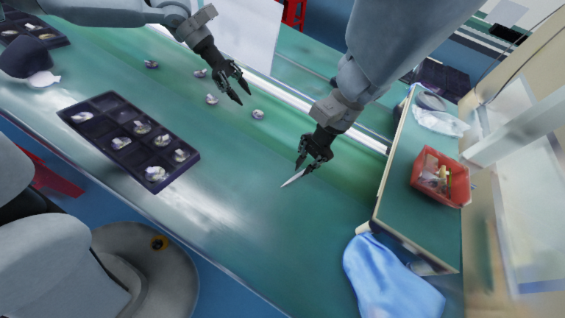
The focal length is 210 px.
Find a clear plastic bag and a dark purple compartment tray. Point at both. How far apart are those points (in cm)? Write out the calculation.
Clear plastic bag: pixel (449, 123), depth ~ 68.6 cm
Dark purple compartment tray: pixel (107, 113), depth ~ 55.6 cm
Offset in the image plane ~ 102.7 cm
Depth offset = 68.6 - 55.6 = 13.0 cm
Distance = sqrt(offset in the image plane**2 + depth offset**2) = sqrt(102.7**2 + 13.0**2) = 103.5 cm
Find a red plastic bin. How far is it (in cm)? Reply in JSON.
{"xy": [460, 194], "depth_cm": 46.7}
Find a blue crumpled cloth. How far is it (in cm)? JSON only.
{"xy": [371, 262], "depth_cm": 44.2}
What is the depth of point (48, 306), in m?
0.382
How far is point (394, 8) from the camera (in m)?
0.184
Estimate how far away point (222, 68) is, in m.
0.604
